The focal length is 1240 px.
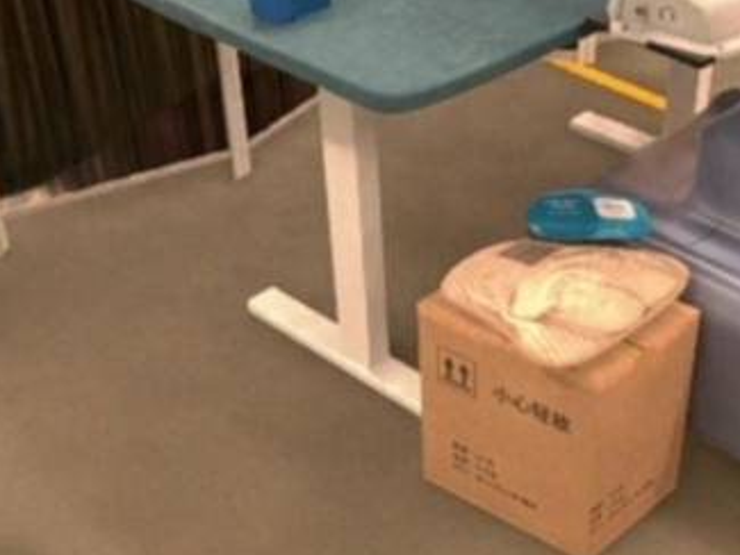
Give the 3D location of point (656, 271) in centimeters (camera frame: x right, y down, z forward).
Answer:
(41.7, -0.9, 178.3)

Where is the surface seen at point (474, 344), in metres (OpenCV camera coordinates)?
(0.153, 0.098, 1.799)

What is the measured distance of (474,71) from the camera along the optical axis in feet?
5.348

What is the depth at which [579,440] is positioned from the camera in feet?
5.726

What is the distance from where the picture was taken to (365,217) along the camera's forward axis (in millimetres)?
2064

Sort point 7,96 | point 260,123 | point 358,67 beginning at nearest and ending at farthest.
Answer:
point 358,67
point 7,96
point 260,123

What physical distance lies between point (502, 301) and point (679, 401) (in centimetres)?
34.6

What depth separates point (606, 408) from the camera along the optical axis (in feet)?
5.595

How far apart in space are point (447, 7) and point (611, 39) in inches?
62.74

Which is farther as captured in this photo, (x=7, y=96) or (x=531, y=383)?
(x=7, y=96)

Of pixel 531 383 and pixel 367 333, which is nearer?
pixel 531 383

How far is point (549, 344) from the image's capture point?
5.468ft

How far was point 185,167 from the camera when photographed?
280.4 cm

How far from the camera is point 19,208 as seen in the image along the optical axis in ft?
8.746

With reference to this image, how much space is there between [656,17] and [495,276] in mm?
422

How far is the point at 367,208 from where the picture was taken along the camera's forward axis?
2059 mm

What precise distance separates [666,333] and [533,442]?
0.254 meters

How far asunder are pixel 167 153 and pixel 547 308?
129.7cm

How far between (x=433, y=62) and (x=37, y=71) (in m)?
1.177

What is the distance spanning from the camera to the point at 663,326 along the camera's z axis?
1759 mm

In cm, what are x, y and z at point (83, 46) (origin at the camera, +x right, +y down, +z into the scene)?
(-57.2, -46.1, 257.3)

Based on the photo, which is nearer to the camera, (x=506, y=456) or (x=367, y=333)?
(x=506, y=456)

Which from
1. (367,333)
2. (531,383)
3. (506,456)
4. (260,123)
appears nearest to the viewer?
(531,383)
